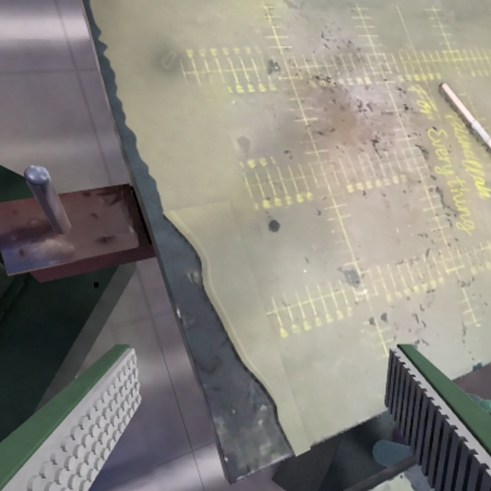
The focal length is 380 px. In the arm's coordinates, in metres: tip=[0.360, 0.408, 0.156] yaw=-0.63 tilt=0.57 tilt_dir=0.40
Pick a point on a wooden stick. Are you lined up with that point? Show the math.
Wooden stick: at (470, 119)
Going straight down, the gripper lands at: (206, 367)
Offset right in the image ≈ 0.273 m
Offset up in the image ≈ 0.262 m
Image right, in the arm's axes = (cos(yaw), sin(yaw)) = (cos(-0.63), sin(-0.63)) = (0.808, -0.589)
Image up, in the arm's axes = (-sin(yaw), cos(yaw)) = (0.589, 0.808)
Move = offset right * image right + offset up * image up = 0.273 * (0.808, -0.589) + 0.262 * (0.589, 0.808) = (0.375, 0.051) m
Goal = tip + move = (0.360, 0.408) + (0.375, 0.051) = (0.735, 0.459) m
Length of the move = sqrt(0.375^2 + 0.051^2) = 0.378 m
Lined up (within 0.02 m)? 0.378 >= 0.02, so no
